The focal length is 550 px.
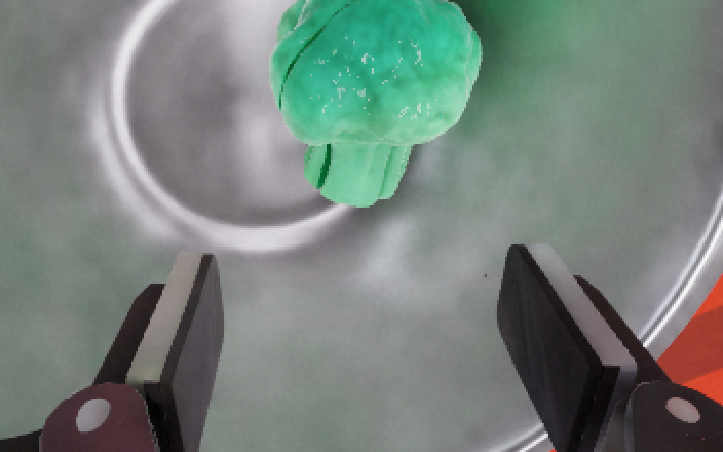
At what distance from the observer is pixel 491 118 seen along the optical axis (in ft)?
0.536

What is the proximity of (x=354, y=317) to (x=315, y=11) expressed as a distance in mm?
99

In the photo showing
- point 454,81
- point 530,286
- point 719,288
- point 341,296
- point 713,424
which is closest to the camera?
point 713,424

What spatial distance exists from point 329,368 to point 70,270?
0.083 meters

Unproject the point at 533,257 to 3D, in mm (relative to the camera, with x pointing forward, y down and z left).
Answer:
(102, 6, -31)

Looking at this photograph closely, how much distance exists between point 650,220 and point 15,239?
0.519 ft

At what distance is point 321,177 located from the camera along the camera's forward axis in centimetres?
15.8

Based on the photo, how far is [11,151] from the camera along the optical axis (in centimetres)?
13.5

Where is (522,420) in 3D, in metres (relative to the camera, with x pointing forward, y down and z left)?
(0.149, 0.050, -0.041)

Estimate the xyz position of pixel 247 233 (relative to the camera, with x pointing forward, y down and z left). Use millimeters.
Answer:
(183, 2, 39)

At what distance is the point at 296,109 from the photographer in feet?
0.396

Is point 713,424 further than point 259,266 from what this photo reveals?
No

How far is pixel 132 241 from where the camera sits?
6.57 inches

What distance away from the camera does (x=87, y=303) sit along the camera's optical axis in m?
0.154

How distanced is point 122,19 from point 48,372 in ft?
0.313

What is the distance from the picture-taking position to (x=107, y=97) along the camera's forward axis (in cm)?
15.2

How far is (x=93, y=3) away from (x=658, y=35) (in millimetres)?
133

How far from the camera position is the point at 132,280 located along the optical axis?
16.5cm

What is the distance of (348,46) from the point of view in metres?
0.116

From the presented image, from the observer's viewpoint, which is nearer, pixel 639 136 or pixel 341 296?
pixel 639 136

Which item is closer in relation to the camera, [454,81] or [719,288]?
[454,81]

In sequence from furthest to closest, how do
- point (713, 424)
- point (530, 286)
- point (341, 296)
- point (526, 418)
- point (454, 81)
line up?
point (341, 296), point (526, 418), point (454, 81), point (530, 286), point (713, 424)
